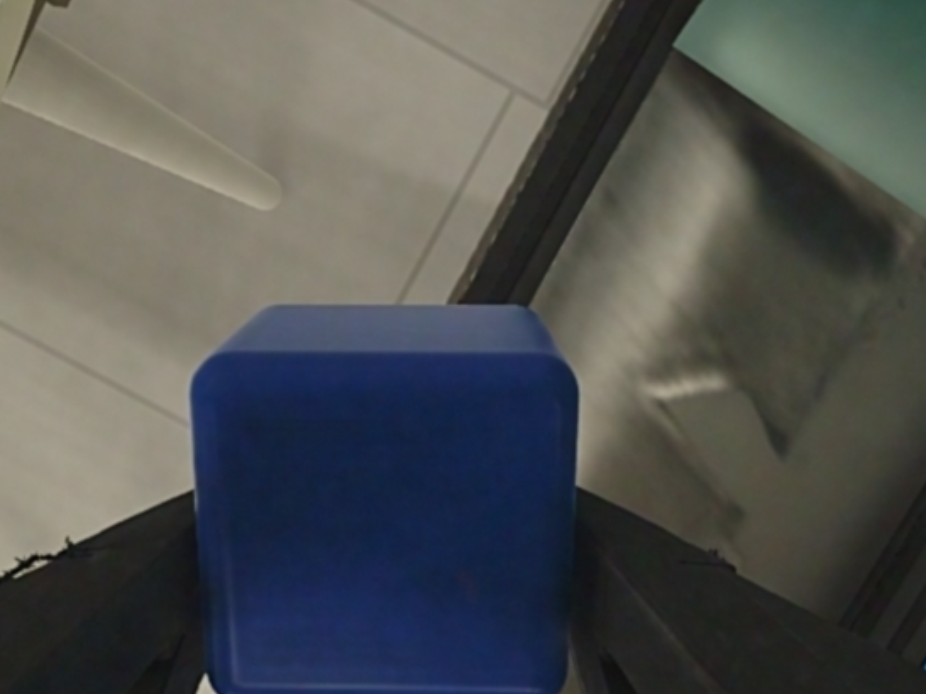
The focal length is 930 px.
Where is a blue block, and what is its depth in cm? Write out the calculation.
Location: (325, 589)
Endpoints: (195, 506), (575, 506)
Apparent size = 575 − 195 = 380 px
Physical size ≈ 4.0 cm
Depth = focal length × physical size / apparent size = 930 × 4.0 / 380 = 9.8 cm
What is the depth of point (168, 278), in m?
1.039
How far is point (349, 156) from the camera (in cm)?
102.3
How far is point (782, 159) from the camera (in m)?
0.302
